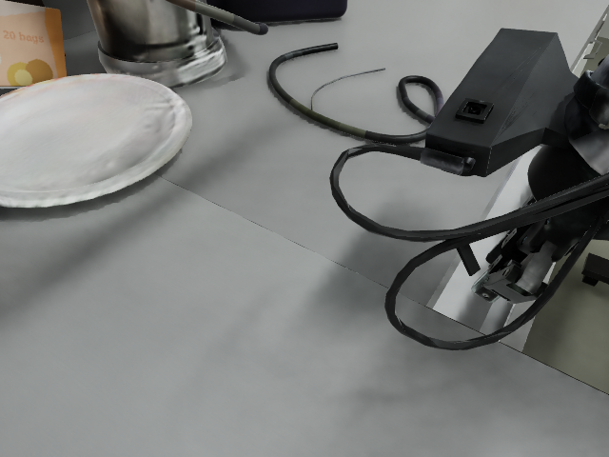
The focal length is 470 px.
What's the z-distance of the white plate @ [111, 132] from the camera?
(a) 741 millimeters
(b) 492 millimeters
b
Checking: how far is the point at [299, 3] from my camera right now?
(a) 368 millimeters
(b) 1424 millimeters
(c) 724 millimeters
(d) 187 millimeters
c
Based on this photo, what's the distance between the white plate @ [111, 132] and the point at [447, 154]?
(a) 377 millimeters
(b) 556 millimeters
a
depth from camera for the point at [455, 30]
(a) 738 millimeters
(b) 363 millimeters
a
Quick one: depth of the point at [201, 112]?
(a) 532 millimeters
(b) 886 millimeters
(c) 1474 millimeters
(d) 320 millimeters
a
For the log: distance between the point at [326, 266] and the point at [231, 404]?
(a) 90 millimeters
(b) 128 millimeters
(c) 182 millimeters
b
